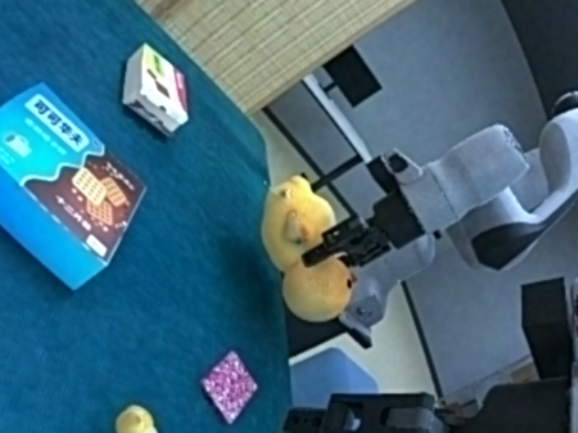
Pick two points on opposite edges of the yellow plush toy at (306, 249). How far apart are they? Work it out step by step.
Physical span ≈ 20.9 cm
Opposite edges: (282, 183), (331, 318)
Span in the image = √((331 - 282)² + (318 - 183)²) = 144 px
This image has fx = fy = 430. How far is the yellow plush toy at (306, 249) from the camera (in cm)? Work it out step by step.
Depth = focal length × physical span / span in the image = 430 × 20.9 / 144 = 62.4 cm
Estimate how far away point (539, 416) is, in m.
0.147
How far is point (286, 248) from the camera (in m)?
0.605
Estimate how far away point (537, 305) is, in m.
0.175
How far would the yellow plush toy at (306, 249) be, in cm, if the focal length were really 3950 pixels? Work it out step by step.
Depth = focal length × physical span / span in the image = 3950 × 20.9 / 144 = 573.3 cm
